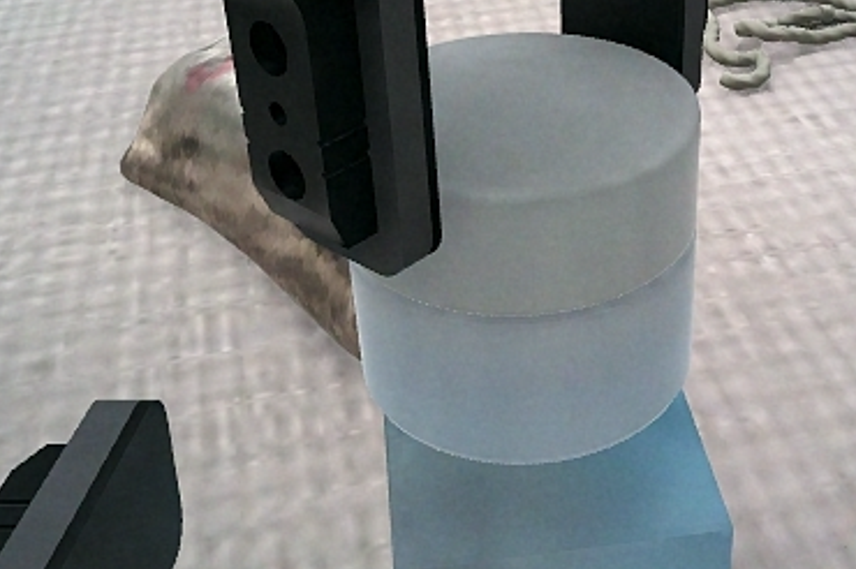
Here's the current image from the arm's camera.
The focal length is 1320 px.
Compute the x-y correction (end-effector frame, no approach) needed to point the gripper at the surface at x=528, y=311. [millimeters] 1 millimetre left; 11 millimetres up
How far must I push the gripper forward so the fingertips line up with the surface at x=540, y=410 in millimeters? Approximately 14 millimetres
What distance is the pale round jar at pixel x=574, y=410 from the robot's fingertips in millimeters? Approximately 17 millimetres
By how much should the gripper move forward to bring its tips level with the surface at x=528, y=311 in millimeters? Approximately 12 millimetres
